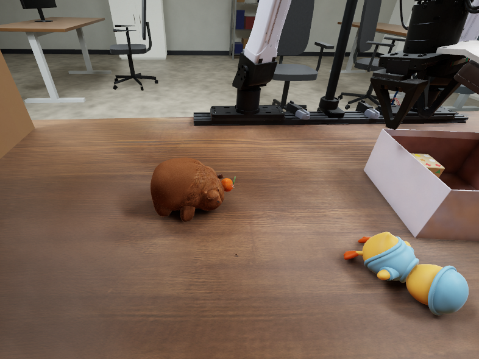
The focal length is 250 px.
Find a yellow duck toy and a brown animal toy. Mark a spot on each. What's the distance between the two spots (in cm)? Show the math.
Yellow duck toy: at (445, 284), depth ≈ 26.0 cm
Brown animal toy: at (184, 174), depth ≈ 35.9 cm
Difference in the image plane ≈ 30.8 cm
Depth difference = 35.9 − 26.0 = 9.9 cm
Straight-line distance = √(difference in the image plane² + depth difference²) = √(30.8² + 9.9²) = 32.4 cm
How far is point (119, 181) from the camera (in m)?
0.473
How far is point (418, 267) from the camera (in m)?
0.289
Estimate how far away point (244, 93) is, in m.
0.643
